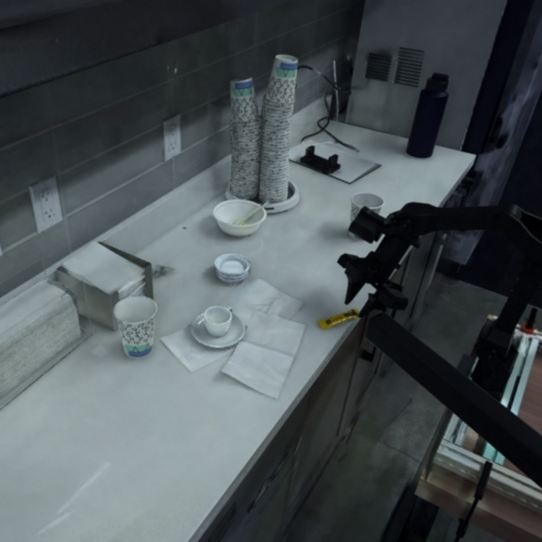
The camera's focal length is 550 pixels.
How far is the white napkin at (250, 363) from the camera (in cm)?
116.6
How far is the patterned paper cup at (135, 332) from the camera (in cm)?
116.9
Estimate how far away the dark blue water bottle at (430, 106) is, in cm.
184.0
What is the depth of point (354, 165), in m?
1.936
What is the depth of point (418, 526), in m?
1.568
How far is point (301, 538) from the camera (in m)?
1.732
